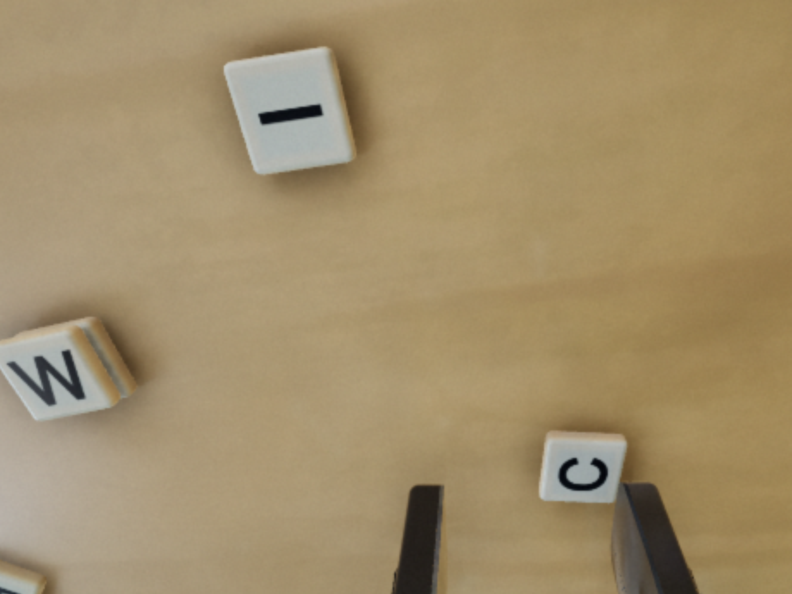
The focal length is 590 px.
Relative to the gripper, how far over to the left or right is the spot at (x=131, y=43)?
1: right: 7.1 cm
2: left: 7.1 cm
2: left: 7.1 cm
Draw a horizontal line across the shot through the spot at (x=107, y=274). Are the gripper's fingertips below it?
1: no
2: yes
2: yes
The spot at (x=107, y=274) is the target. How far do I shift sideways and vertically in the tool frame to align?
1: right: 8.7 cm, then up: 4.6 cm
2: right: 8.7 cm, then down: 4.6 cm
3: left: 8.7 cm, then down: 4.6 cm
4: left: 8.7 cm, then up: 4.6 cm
4: left: 8.7 cm, then up: 4.6 cm
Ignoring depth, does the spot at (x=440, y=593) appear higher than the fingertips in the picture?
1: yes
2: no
2: no
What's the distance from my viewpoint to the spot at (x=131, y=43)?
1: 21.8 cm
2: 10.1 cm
2: 10.1 cm
